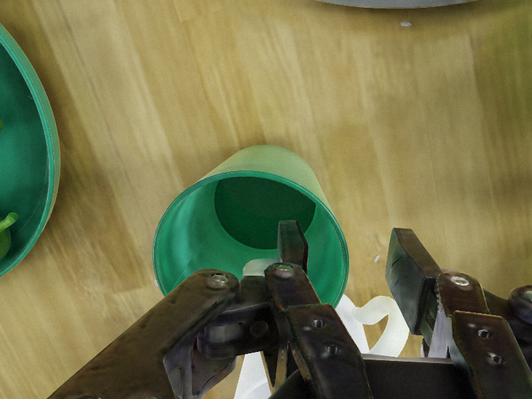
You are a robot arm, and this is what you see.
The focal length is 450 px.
lateral offset of pixel x=436, y=49 from the gripper fingers? Answer: right: 53 mm
Pixel x=494, y=293 within 100 mm of the fingers' ends? Answer: no
How far does pixel x=192, y=233 sit from the gripper fingertips? Answer: approx. 76 mm
Range to pixel x=436, y=49? Answer: approx. 218 mm
How much should the hand move up or down, in its own frame, to line up with pixel x=436, y=49? Answer: up: 68 mm
